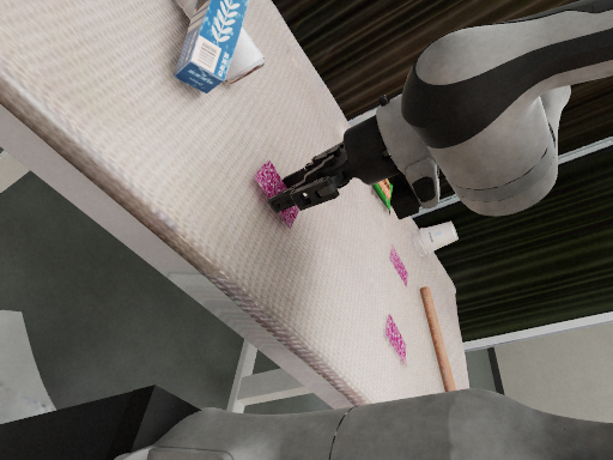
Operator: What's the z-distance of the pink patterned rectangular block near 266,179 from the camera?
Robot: The image puts the pink patterned rectangular block near 266,179 at a depth of 56.4 centimetres.
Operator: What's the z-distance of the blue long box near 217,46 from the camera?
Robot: The image puts the blue long box near 217,46 at a depth of 47.2 centimetres.
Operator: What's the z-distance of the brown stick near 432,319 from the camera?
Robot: The image puts the brown stick near 432,319 at a depth of 97.4 centimetres.
